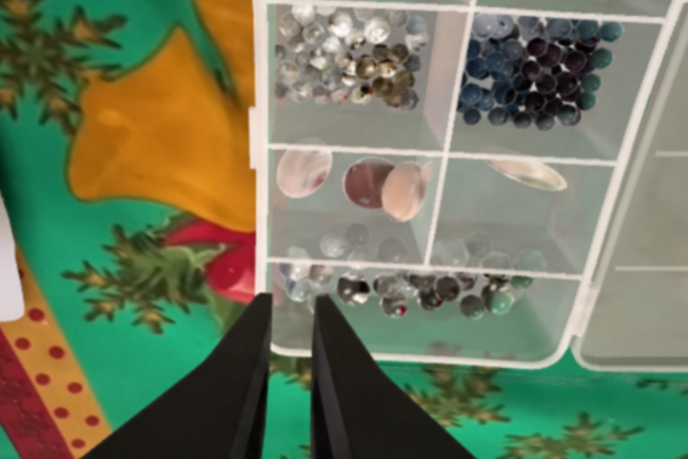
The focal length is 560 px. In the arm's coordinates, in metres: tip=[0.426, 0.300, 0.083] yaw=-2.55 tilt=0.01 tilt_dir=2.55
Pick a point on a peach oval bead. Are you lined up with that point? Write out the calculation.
Peach oval bead: pixel (402, 198)
Going straight down, the gripper lands at: (297, 184)
Gap right in the picture ≈ 0.028 m
Gap up in the picture ≈ 0.008 m (as if seen from straight overhead; perspective puts the point's pixel below the landing spot)
Picture right, in the arm's axes = (cos(yaw), sin(yaw)) = (cos(-2.55), sin(-2.55)) = (-0.830, -0.558)
Picture up, in the arm's axes = (-sin(yaw), cos(yaw)) = (0.558, -0.830)
Move = gap right × picture right + gap up × picture up = 0.028 × (-0.830, -0.558) + 0.008 × (0.558, -0.830) = (-0.019, -0.022) m
New position = tip + move = (0.426, 0.300) + (-0.019, -0.022) = (0.407, 0.278) m
Distance to move = √((-0.019)² + (-0.022)²) = 0.029 m
Lined up (within 0.02 m)? 0.029 ≥ 0.02, so no
